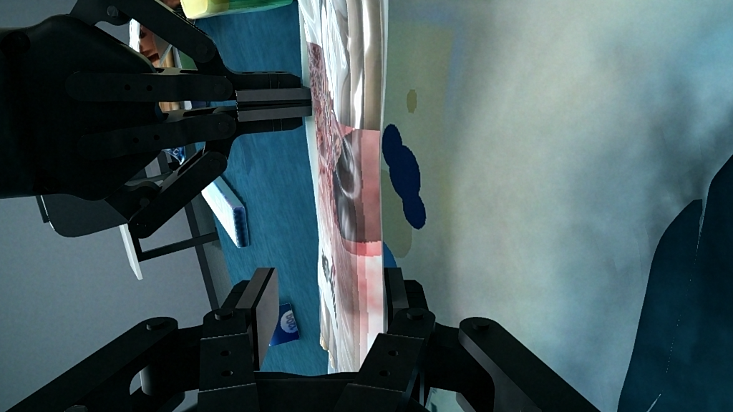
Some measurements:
Who's farther from the camera here, point (323, 201) or point (507, 404)?
1: point (323, 201)
2: point (507, 404)
1: point (323, 201)
point (240, 202) or point (668, 242) nearer to camera
1: point (668, 242)
2: point (240, 202)
1: point (668, 242)
How far apart, point to point, are point (682, 159) and point (340, 248)?
1: 0.210 meters
2: 0.052 meters
3: 0.105 meters
3: 0.105 meters
What's the distance to point (682, 159) from the camera position?
1: 0.090 meters
2: 0.147 meters
2: 0.147 meters
Where along the depth axis is point (340, 248), counting from the camera?
1: 0.085 meters
2: 0.186 meters
3: 0.406 meters
2: 0.186 meters
From the camera, how far is point (428, 260)?
1: 0.358 meters
2: 0.115 meters
3: 0.065 meters
4: 0.203 meters
4: 0.203 meters
Measure how far point (428, 260) and point (668, 242) are from each other.
1: 0.050 meters
2: 0.021 meters
3: 0.032 meters
4: 0.078 meters
4: 0.078 meters
